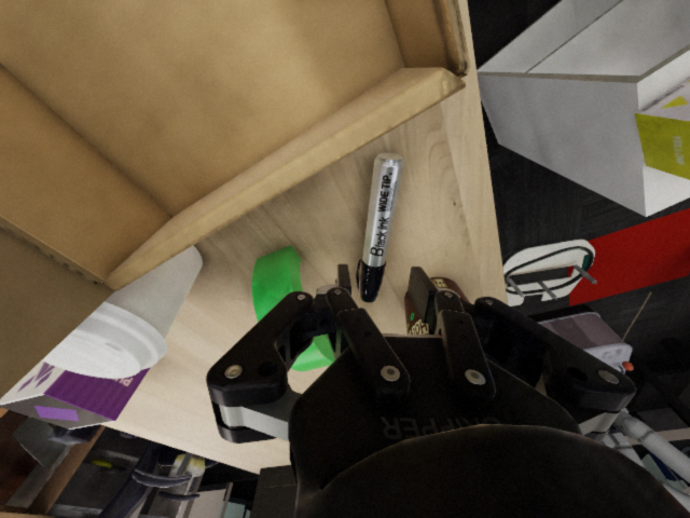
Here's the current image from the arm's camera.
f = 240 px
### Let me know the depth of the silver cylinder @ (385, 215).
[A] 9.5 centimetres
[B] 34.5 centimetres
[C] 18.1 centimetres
C

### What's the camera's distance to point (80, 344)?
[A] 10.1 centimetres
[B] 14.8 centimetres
B

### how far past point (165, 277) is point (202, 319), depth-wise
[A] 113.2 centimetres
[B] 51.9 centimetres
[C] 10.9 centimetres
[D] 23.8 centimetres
C

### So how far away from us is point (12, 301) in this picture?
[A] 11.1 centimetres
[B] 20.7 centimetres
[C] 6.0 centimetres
A

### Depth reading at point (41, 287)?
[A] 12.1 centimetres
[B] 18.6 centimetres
A

